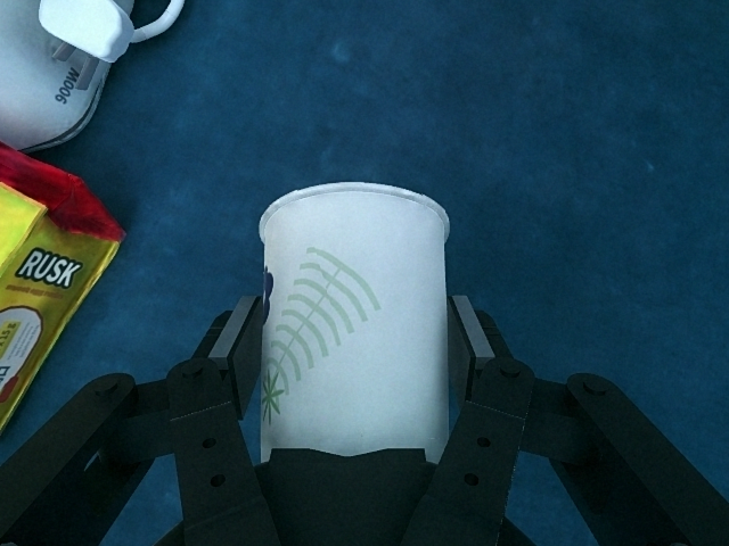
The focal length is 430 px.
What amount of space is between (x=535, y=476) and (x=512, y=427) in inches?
6.82

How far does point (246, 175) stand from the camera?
0.826 ft

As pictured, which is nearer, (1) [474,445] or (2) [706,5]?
(1) [474,445]

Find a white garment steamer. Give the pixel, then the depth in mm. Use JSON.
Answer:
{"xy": [109, 23], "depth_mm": 200}

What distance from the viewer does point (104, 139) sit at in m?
0.254

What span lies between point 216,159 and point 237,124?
2.5cm

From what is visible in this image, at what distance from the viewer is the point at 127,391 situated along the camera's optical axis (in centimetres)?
10.0

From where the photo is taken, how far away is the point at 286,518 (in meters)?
0.073

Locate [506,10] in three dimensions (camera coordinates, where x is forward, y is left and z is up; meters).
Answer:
(0.275, -0.091, 0.168)

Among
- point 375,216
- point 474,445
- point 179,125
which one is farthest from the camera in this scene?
point 179,125

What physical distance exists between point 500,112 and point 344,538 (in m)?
0.254

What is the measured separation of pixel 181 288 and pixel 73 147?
0.356ft

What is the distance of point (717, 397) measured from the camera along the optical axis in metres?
0.235

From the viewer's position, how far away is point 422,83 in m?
0.265

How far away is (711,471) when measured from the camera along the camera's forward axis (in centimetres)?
22.8

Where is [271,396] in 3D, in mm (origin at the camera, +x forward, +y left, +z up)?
(119, 26, -34)

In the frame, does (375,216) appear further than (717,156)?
No

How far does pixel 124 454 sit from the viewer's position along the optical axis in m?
0.103
